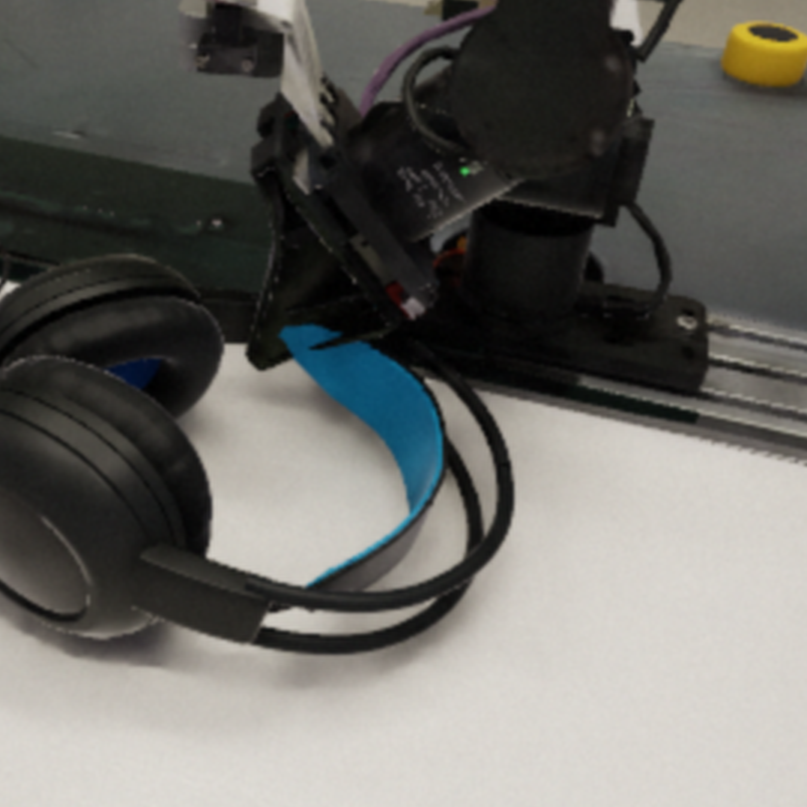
**Question:** Would a ruler show the yellow cylinder at (x=763, y=64) as wider than 0.03m? Yes or no?
**Answer:** yes

**Question:** distance from the yellow cylinder at (x=763, y=64) to the black headphones at (x=100, y=390) (m)? Leave out the unit.
**Answer:** 0.700

